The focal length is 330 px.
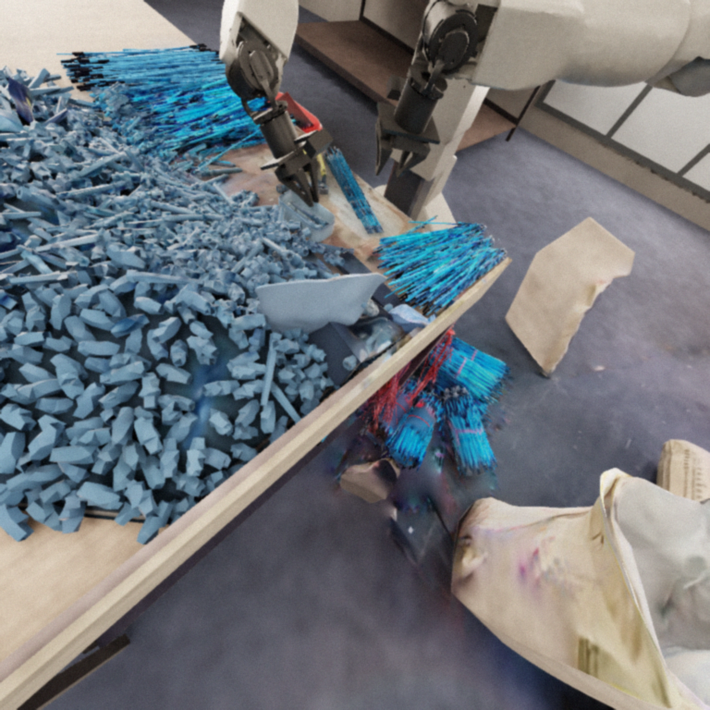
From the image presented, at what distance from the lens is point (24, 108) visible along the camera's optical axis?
0.598m

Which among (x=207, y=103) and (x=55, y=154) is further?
(x=207, y=103)

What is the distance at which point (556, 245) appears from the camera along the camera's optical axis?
1.446 metres

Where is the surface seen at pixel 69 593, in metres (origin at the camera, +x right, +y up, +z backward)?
(-0.299, -0.251, -0.343)

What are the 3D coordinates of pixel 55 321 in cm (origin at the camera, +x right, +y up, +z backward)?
(-37.4, 4.2, -40.7)

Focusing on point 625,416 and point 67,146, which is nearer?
point 67,146

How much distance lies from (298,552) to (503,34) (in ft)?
4.200

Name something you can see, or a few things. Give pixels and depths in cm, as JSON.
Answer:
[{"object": "pale blue-grey curved sheet", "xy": [322, 306], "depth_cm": 43.9}]

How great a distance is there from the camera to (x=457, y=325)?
1.693 meters

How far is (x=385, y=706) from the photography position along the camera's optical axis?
0.920m

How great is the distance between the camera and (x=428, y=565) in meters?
1.119

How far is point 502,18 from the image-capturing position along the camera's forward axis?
401 millimetres

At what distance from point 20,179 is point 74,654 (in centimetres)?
64.4

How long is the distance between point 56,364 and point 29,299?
0.414ft

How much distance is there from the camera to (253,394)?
43.2 cm

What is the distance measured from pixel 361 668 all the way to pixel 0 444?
1.084m

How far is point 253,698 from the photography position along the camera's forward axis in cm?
87.2

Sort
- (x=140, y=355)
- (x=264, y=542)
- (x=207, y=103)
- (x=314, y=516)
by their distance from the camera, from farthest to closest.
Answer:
1. (x=314, y=516)
2. (x=264, y=542)
3. (x=207, y=103)
4. (x=140, y=355)
